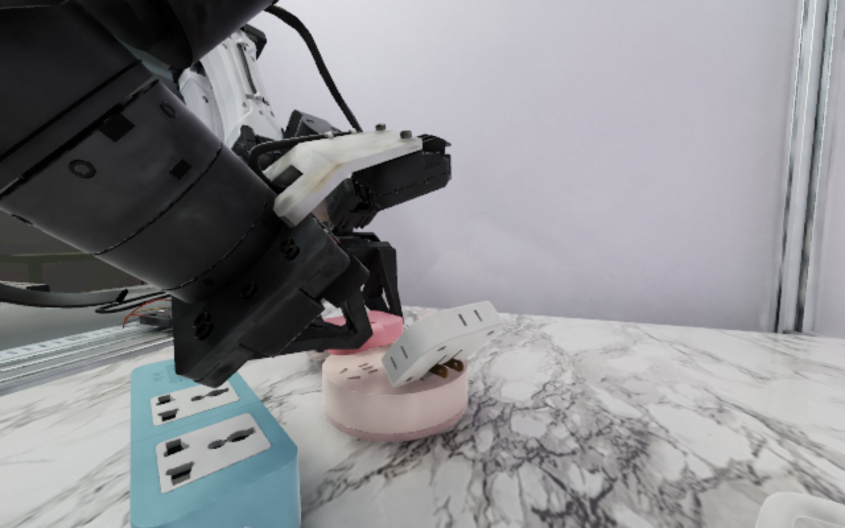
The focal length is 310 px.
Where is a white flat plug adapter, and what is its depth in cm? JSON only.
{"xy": [433, 337], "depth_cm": 14.9}
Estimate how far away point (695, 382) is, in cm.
24.6
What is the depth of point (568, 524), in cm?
12.4
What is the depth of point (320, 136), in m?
0.159
